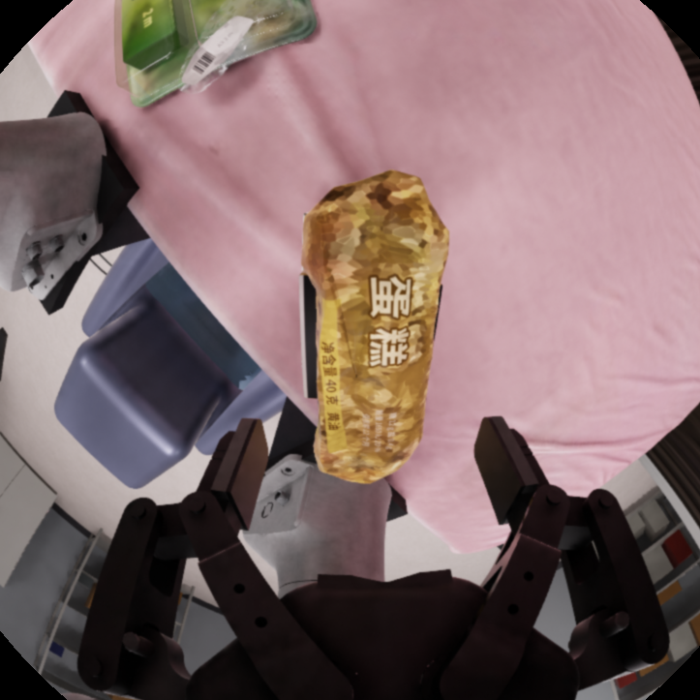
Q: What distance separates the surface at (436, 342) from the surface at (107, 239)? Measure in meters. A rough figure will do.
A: 0.40 m
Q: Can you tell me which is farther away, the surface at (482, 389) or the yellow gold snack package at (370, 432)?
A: That's the surface at (482, 389).
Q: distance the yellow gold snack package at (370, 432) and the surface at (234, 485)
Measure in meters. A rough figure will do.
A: That's roughly 0.11 m.
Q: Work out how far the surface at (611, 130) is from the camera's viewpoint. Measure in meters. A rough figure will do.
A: Roughly 0.18 m.
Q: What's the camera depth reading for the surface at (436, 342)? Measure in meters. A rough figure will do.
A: The camera is 0.29 m from the surface at (436, 342).
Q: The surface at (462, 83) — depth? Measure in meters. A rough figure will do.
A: Looks like 0.18 m.
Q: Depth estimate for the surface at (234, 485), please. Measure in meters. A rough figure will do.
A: I'd estimate 0.08 m.
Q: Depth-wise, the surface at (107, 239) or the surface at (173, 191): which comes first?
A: Should be the surface at (173, 191).
